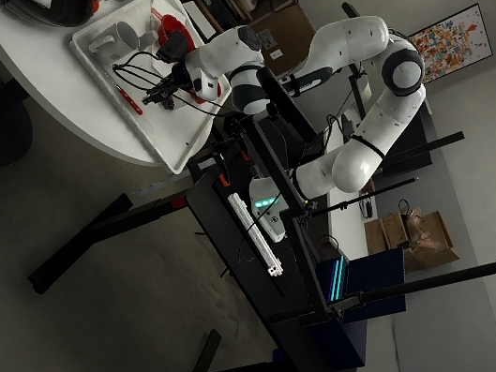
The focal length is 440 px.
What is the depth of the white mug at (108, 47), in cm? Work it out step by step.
Real size ≈ 12.8 cm
Endpoints: (94, 57), (135, 30)
Size in the image = √((135 − 94)² + (57 − 30)²) = 49 px
Depth = focal length × real size / size in the image = 440 × 12.8 / 49 = 114.9 cm
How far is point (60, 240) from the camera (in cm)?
173.6
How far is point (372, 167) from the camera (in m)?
1.251
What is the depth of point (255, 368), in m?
1.898
